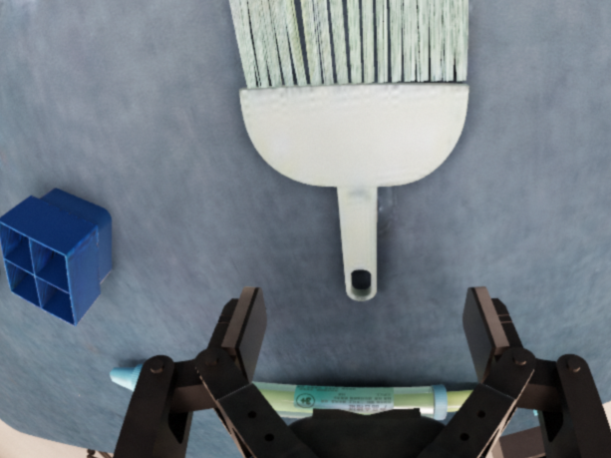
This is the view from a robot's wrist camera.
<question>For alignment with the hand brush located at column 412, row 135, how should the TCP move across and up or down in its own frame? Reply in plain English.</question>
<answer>Shift 1.0 inches right and 2.0 inches up.</answer>
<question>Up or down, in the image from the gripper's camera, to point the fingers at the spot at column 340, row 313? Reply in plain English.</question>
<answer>Nudge it down.</answer>
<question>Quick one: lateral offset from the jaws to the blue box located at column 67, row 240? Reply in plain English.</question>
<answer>Probably 7.1 inches left.</answer>
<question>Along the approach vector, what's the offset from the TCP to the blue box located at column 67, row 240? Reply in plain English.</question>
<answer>1.2 inches in the pointing direction.</answer>
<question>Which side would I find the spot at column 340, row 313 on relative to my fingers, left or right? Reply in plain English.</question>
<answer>The spot at column 340, row 313? left.</answer>
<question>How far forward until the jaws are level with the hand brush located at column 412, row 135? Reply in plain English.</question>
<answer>Around 2.7 inches forward.</answer>
